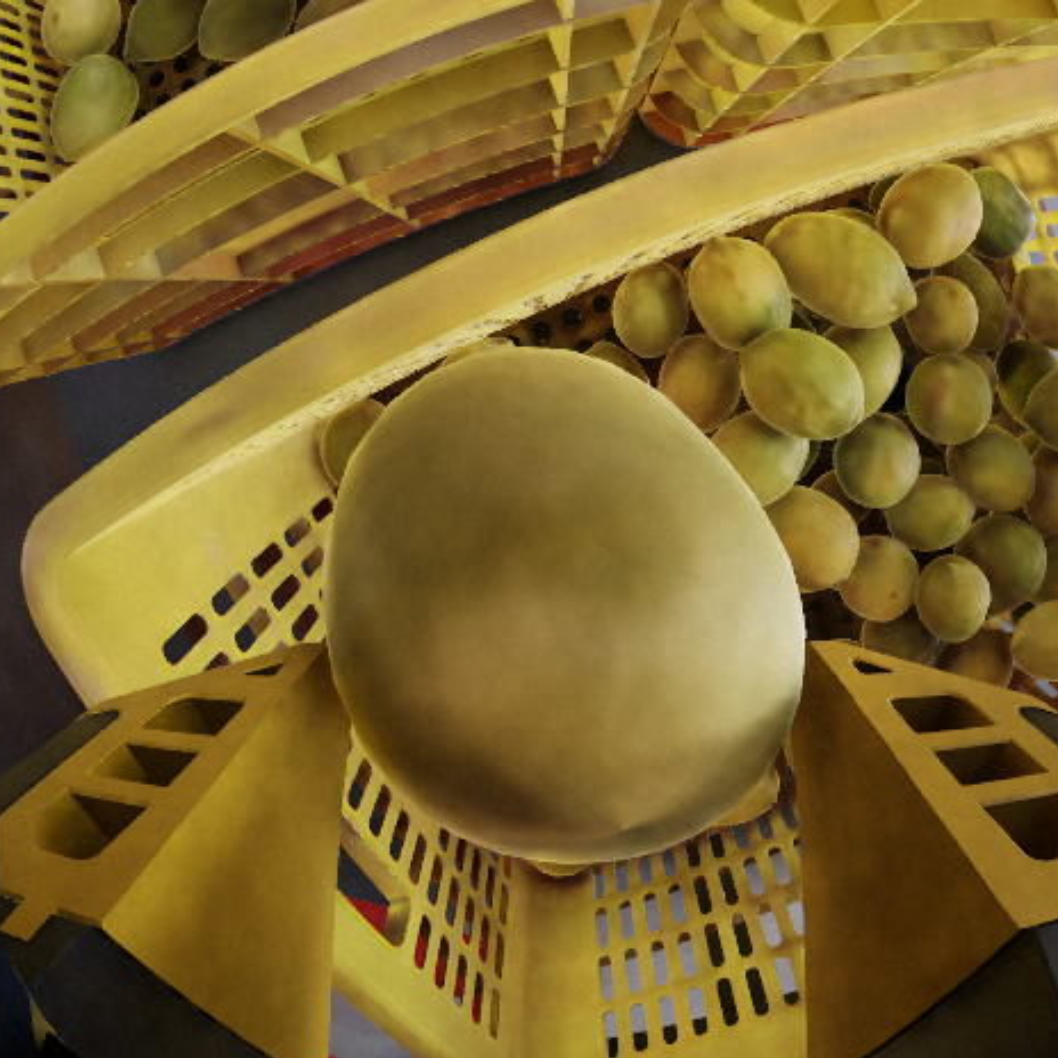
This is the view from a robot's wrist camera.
Across, is the large fruit at (509, 564) bigger than 100 millimeters? Return a boolean. false
Tell me how far into the scene the lemon at (783, 391) sits, measured from the camera. (Unit: mm) The lemon at (783, 391) sits about 283 millimeters away.
Estimate the distance between the camera and the large fruit at (509, 564). (Unit: mm) Depth: 68 millimeters.
